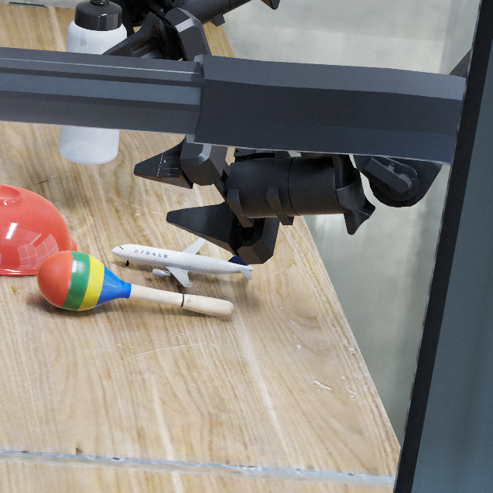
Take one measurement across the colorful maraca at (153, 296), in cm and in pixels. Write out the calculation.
True size ≈ 20.1 cm
Endpoints: (37, 273), (233, 312)
Size in the image = √((233 − 37)² + (312 − 273)²) = 200 px
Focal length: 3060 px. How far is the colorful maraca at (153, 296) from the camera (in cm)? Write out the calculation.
Depth = focal length × true size / size in the image = 3060 × 20.1 / 200 = 307.5 cm
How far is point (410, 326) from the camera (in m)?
4.046
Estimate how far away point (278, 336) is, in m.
2.983
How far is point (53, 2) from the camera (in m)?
3.844
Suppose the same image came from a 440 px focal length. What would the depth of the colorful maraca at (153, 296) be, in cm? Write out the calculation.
Depth = focal length × true size / size in the image = 440 × 20.1 / 200 = 44.2 cm
